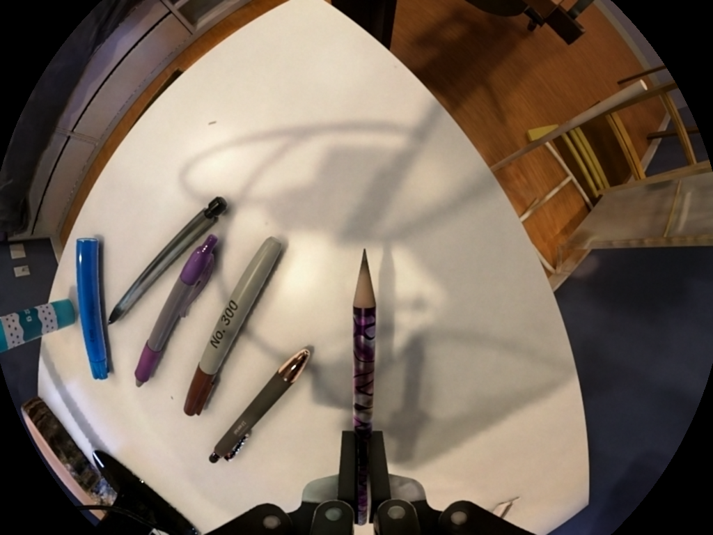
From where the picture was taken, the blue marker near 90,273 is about 114 millimetres away.
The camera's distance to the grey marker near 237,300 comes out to 112 millimetres.
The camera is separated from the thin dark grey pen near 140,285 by 116 millimetres.
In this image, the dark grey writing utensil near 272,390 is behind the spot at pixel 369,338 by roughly 37 millimetres.
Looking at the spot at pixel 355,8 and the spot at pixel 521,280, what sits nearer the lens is the spot at pixel 521,280.
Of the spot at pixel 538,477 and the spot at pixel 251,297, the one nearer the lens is the spot at pixel 251,297.
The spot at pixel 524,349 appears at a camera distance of 124 millimetres.
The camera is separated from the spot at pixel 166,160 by 116 millimetres.
